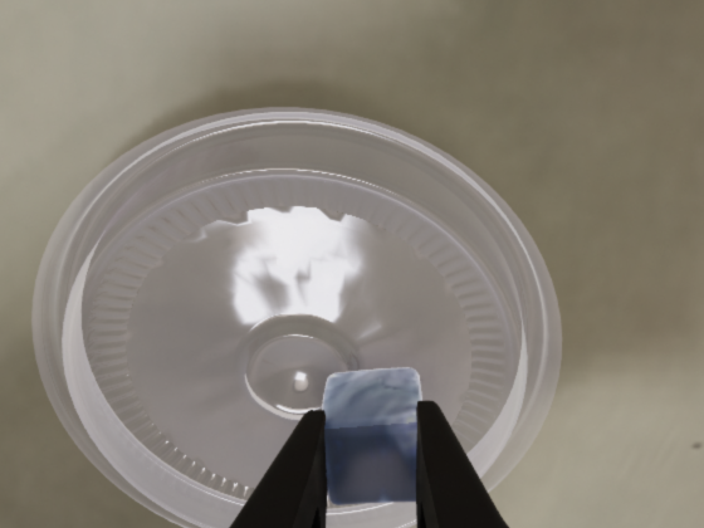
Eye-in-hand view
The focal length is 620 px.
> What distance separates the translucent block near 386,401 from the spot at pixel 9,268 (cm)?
8.0 cm
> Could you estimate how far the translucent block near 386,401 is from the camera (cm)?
10.9 cm
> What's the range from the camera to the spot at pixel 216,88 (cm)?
11.0 cm
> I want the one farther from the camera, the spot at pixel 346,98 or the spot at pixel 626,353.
The spot at pixel 626,353
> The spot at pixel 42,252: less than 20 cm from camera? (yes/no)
Yes
